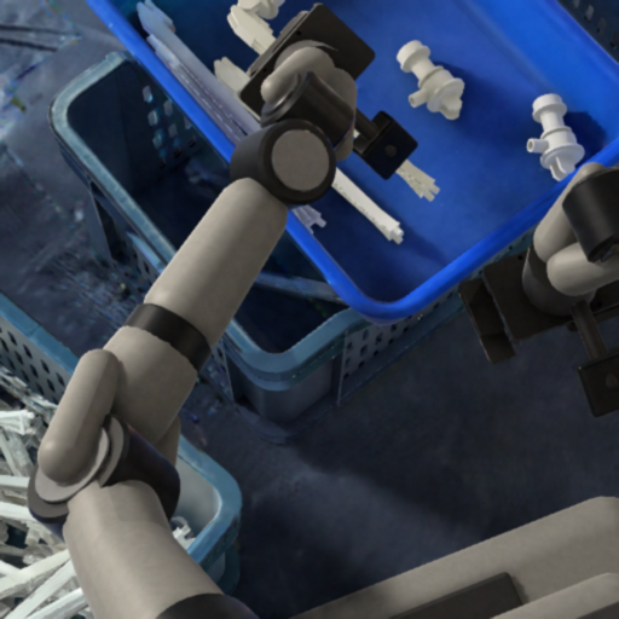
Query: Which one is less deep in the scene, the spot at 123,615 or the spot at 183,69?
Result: the spot at 123,615
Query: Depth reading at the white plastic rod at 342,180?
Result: 1.67 metres
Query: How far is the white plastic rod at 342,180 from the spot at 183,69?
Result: 0.18 metres
